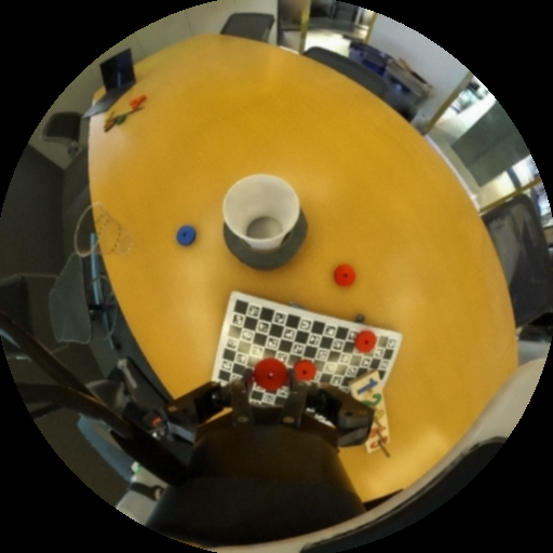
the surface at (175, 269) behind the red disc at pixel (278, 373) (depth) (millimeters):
130
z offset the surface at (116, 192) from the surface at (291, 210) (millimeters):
91
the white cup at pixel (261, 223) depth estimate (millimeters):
313
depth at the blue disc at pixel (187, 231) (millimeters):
309
